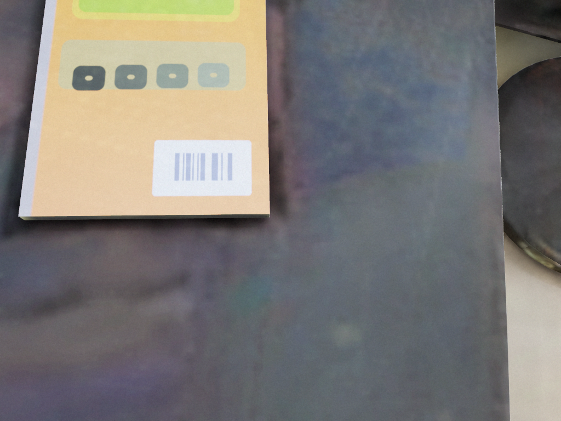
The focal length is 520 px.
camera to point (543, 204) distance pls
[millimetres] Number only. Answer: 694
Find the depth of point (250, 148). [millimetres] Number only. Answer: 291
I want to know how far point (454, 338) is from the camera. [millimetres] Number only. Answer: 275
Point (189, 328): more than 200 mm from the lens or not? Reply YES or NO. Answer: YES
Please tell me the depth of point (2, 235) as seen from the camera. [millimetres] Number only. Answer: 276
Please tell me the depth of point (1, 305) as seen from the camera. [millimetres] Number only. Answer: 265
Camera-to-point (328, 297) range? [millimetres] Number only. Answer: 277
